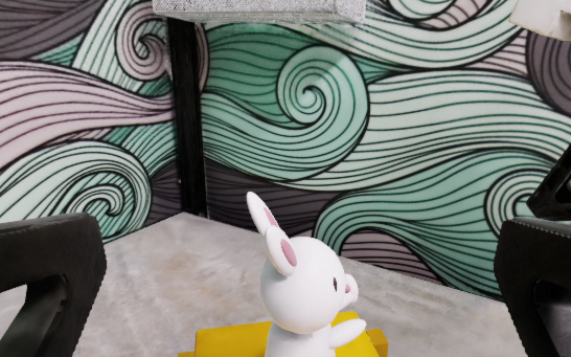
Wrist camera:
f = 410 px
The distance from the camera to the spot at pixel (55, 348) is 2.7 in.
The camera is separated from the spot at pixel (26, 307) by 2.8 in.
The straight-line distance between the spot at pixel (55, 348) and the spot at pixel (200, 218) is 22.2 in.
The distance between the lens and the spot at pixel (480, 223) is 18.5 in.
Comparing the spot at pixel (200, 218) and the spot at pixel (374, 188), the smaller distance from the camera belongs to the spot at pixel (374, 188).
Relative to the camera, the spot at pixel (314, 233) sits at a depth of 23.8 in.
